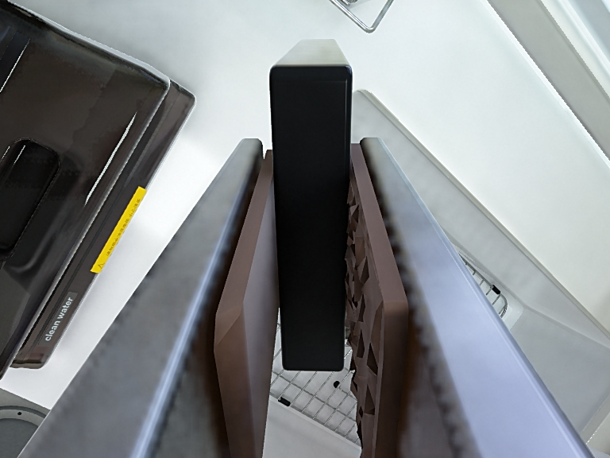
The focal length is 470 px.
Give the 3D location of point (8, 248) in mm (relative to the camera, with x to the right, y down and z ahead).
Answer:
(-218, 14, 347)

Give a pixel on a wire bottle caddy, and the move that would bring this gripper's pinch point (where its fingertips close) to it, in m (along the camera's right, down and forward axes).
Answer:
(335, 1), offset (0.021, -0.160, 0.253)

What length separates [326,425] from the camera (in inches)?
32.54

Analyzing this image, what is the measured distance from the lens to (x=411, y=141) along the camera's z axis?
51.6 cm

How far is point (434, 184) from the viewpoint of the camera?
0.600 m

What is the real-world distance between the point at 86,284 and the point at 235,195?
386mm

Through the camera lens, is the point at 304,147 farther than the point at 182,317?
Yes

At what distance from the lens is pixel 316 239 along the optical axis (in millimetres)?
72

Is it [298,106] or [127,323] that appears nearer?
[127,323]

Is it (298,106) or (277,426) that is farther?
(277,426)

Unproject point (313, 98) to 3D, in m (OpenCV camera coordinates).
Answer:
(0.001, -0.017, 0.063)

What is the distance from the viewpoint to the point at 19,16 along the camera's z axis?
1.006 feet

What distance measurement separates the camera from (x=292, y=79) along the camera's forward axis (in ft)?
0.203

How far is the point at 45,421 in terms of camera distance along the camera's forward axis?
0.027 meters

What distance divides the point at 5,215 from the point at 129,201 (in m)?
0.088

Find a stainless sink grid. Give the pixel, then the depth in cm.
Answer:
[336, 383], 82.7 cm

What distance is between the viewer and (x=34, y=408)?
854mm

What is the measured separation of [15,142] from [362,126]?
0.391 meters

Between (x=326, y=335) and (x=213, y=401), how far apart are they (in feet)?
0.135
